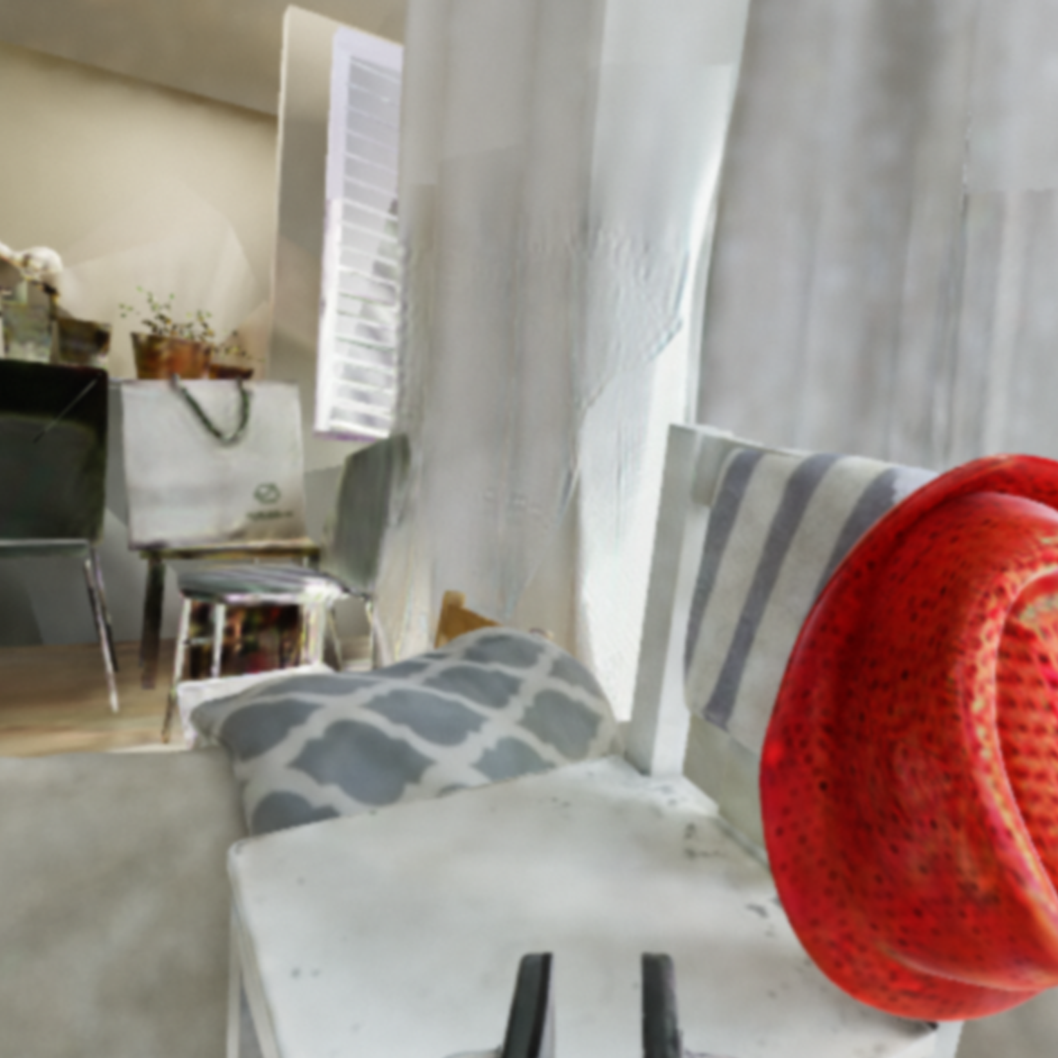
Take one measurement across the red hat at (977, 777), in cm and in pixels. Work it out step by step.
Actual size ~ 24.2 cm
Edges: (949, 472), (999, 1012)
Apparent size = sqrt((999 - 949)**2 + (1012 - 472)**2) = 542 px
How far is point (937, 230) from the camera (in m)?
0.817
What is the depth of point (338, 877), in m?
0.422
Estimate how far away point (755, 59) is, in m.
0.977
